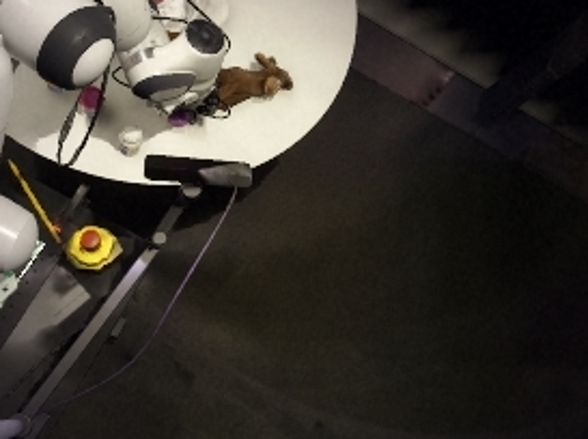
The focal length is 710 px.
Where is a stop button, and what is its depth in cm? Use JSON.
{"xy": [93, 242], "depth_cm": 131.2}
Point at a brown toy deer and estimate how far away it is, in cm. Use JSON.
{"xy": [242, 78], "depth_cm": 155.5}
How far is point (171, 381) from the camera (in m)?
2.127
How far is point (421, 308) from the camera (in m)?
2.477
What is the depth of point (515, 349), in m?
2.571
